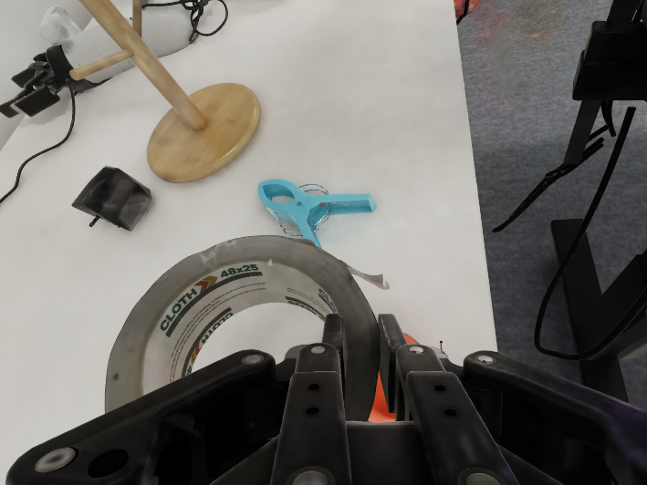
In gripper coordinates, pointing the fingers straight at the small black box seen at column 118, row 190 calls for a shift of 25 cm left and 6 cm up.
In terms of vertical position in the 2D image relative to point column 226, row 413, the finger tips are further up.
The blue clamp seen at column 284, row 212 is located 22 cm from the end effector's fingertips.
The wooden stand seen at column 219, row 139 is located 37 cm from the end effector's fingertips.
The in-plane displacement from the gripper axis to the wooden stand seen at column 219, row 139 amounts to 15 cm left and 13 cm up.
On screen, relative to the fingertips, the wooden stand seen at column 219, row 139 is higher.
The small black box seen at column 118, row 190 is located 37 cm from the end effector's fingertips.
